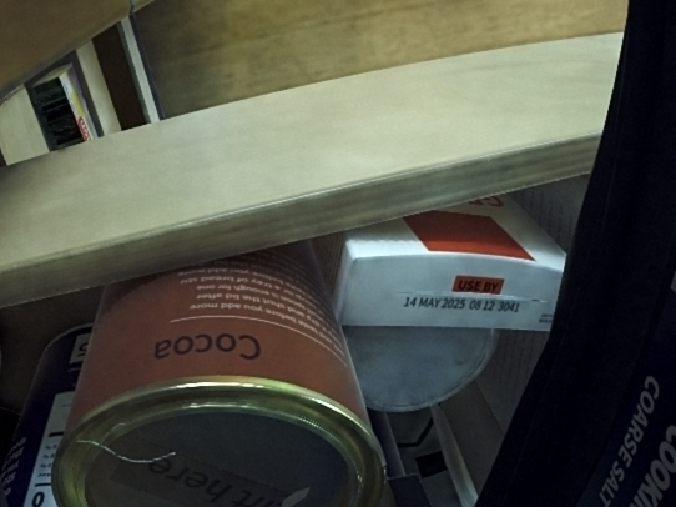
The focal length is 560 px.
### As seen in the photo, which lies farther from the camera: point column 193, row 267 or point column 455, row 75?
point column 455, row 75

### At what distance from the camera does point column 216, row 295 appear? In cm, please. Number only.
12.4

### What's the distance from my viewpoint to point column 510, row 327? In cm, please. Number only.
15.4

### Of point column 150, row 364 and point column 334, row 176, which lies nearer to the camera?
point column 150, row 364

### Quick sanity check: point column 578, row 44 more than 12 cm out from the camera? Answer yes or no.
yes

